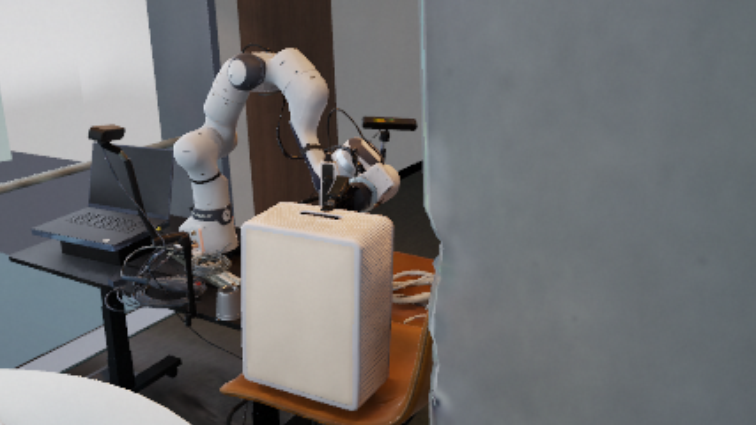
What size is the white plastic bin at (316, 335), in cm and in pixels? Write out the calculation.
Real size ≈ 40.2 cm
Edge pixels: (316, 205), (316, 400)
Size in pixels = 400 − 205 = 195 px
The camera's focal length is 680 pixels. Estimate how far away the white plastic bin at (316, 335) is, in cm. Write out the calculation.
Depth = focal length × real size ÷ size in pixels = 680 × 40.2 ÷ 195 = 140.2 cm
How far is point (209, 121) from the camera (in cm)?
207.5
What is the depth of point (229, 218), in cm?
212.0
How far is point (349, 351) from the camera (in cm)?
134.1
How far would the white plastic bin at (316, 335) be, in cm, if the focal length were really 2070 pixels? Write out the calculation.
Depth = focal length × real size ÷ size in pixels = 2070 × 40.2 ÷ 195 = 426.7 cm
